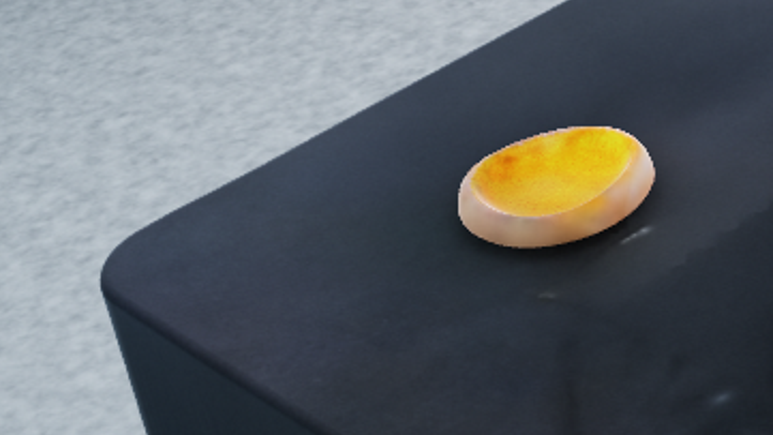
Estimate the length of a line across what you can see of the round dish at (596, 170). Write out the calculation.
Actual span ≈ 10.5 cm
Opposite edges: (458, 212), (652, 163)
Apparent span = √((652 - 458)² + (212 - 163)²) = 200 px
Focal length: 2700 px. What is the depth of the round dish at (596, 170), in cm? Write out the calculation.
Depth = focal length × actual span / apparent span = 2700 × 10.5 / 200 = 141.8 cm
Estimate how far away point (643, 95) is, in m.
1.508
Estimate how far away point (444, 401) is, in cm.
129.1
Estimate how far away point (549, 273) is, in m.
1.371
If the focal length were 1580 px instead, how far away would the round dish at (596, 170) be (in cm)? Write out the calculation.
Depth = focal length × actual span / apparent span = 1580 × 10.5 / 200 = 83.0 cm
